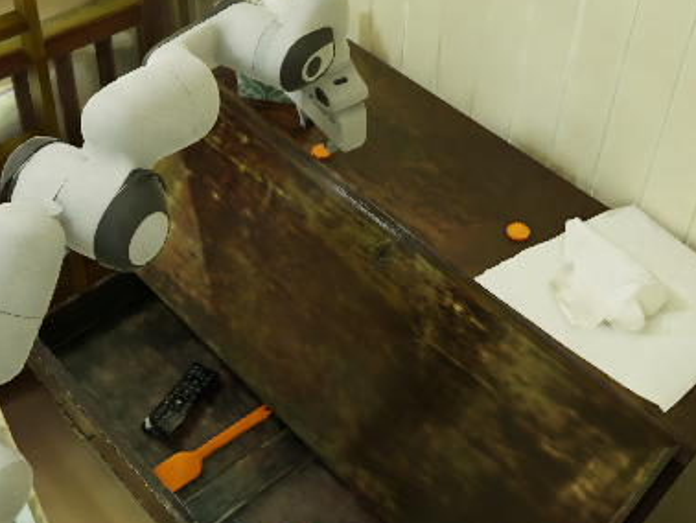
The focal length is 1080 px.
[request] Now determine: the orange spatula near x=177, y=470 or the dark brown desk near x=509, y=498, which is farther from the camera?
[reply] The orange spatula
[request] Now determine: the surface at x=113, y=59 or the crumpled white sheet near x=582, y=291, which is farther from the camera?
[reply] The surface at x=113, y=59
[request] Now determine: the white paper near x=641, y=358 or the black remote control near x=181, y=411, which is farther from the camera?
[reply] The black remote control
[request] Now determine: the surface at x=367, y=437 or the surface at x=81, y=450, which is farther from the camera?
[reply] The surface at x=81, y=450
